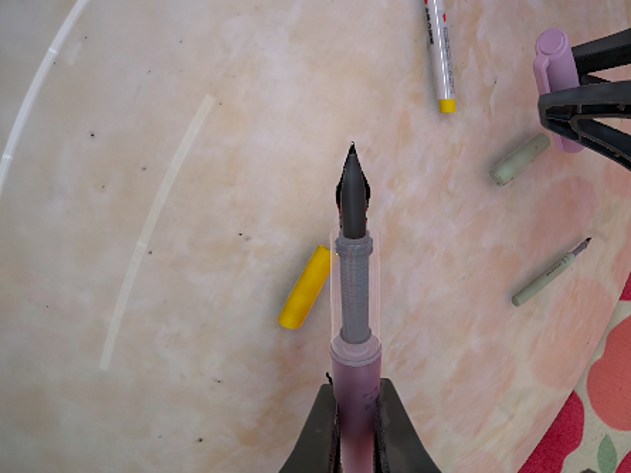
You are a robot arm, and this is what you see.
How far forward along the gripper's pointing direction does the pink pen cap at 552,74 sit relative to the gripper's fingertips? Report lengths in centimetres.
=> 5 centimetres
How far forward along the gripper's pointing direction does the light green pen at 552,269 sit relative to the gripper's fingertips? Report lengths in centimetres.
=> 16 centimetres
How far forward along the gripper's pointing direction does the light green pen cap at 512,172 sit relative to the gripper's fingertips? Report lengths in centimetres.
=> 14 centimetres
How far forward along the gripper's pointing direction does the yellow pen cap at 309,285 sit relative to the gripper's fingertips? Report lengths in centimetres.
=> 7 centimetres
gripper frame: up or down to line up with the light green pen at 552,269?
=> down
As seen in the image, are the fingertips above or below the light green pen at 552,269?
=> below
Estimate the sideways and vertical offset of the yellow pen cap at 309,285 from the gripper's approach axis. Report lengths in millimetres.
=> left: 20 millimetres and down: 13 millimetres
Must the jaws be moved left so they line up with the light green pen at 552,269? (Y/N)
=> N
